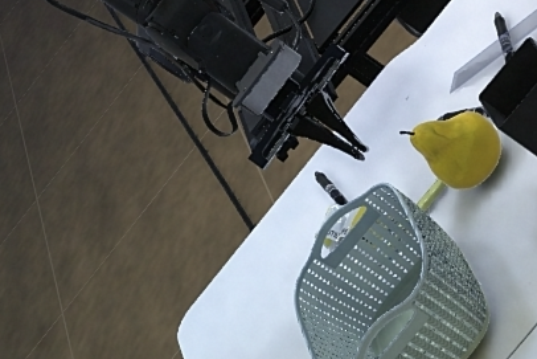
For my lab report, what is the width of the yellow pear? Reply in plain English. 0.07 m, roughly.
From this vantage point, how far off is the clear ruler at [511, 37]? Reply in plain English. Somewhere near 2.31 m.
